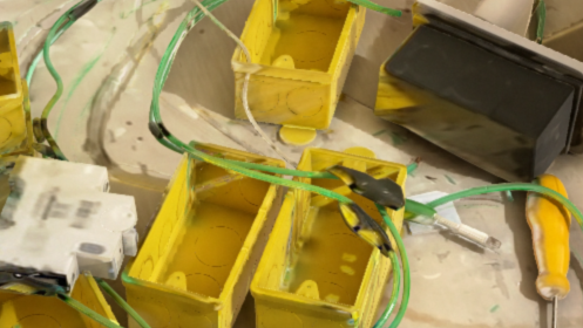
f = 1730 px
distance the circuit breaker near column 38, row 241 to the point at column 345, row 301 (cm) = 16
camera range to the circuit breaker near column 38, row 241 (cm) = 87
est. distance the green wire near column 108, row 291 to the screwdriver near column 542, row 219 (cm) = 24
